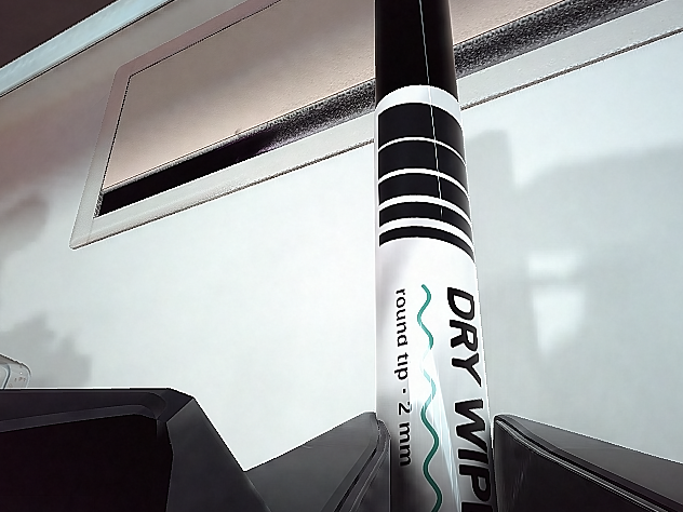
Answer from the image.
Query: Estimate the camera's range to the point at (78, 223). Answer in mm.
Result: The point at (78, 223) sits about 315 millimeters away.
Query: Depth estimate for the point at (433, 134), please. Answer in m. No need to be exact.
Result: 0.10 meters.
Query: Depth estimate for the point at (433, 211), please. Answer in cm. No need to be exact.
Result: Its depth is about 9 centimeters.
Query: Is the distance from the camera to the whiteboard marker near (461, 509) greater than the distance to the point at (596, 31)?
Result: No
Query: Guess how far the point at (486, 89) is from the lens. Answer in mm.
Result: I'd say 212 millimeters.
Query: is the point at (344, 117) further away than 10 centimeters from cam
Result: Yes
